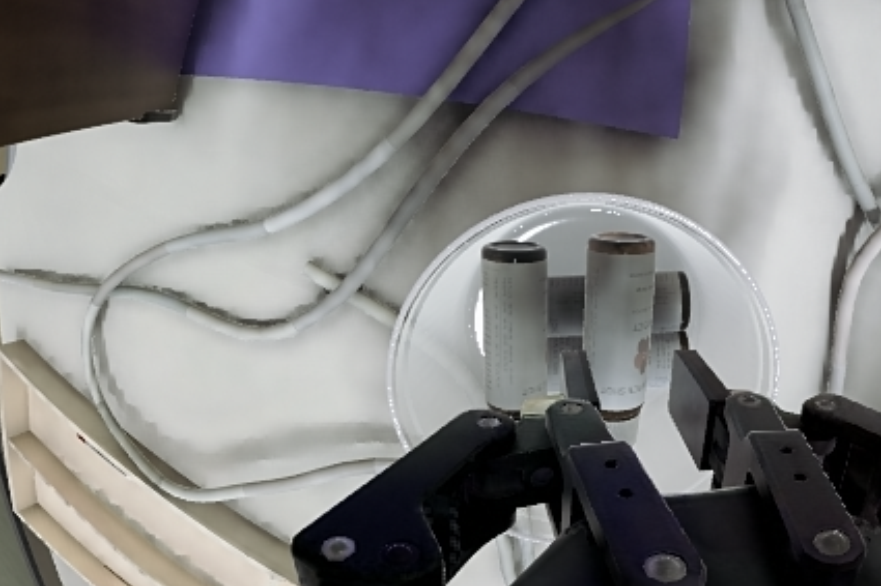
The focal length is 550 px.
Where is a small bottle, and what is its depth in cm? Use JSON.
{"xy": [513, 338], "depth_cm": 18.2}
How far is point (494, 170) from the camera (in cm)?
22.2
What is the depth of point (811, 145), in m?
0.200
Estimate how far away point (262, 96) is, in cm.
23.3
